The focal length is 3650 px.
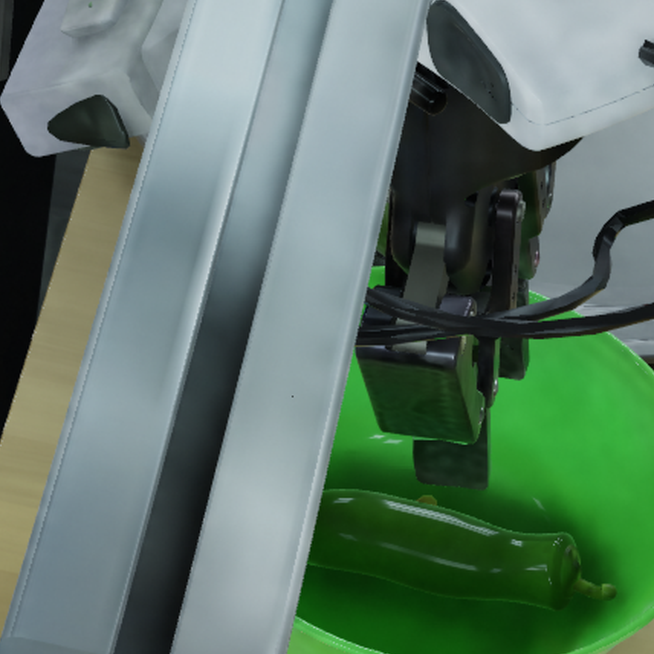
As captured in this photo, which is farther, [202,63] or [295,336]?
[202,63]

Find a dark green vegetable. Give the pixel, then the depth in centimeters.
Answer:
(456, 543), 109.3 centimeters

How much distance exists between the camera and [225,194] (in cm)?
58.2

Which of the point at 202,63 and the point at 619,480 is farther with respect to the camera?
the point at 619,480

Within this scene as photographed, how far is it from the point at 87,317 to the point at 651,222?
20.1 cm

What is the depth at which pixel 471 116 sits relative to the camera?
3.049ft

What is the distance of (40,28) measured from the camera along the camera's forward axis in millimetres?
926

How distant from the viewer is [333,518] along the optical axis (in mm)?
1095

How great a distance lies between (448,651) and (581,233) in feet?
0.635

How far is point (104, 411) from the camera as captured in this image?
54.6cm

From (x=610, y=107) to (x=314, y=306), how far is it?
31.3 cm

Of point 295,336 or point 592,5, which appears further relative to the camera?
point 592,5

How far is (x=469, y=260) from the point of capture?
962 millimetres

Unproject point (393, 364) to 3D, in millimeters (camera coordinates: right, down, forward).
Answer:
(17, 10, 953)

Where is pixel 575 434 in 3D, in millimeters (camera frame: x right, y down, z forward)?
(76, 33, 1119)

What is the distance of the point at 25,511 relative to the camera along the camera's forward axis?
1118 millimetres

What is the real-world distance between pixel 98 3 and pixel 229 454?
387 millimetres

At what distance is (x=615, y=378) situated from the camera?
110.6 cm
